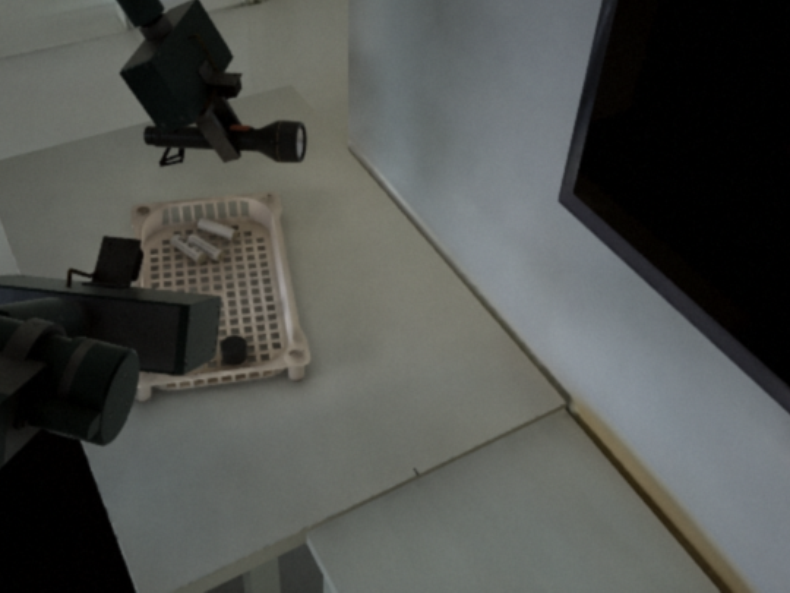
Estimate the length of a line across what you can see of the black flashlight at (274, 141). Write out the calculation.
Physical size: about 8.7 cm
Opposite edges: (234, 141), (306, 141)
Size in the image = 306 - 234 = 72 px
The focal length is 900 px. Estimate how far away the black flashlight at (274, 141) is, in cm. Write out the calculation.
Distance = focal length * physical size / size in the image = 900 * 8.7 / 72 = 108.7 cm
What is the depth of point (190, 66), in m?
1.008
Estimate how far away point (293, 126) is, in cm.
105.3
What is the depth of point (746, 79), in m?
0.488
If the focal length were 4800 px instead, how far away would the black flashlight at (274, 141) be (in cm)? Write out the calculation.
Distance = focal length * physical size / size in the image = 4800 * 8.7 / 72 = 580.0 cm
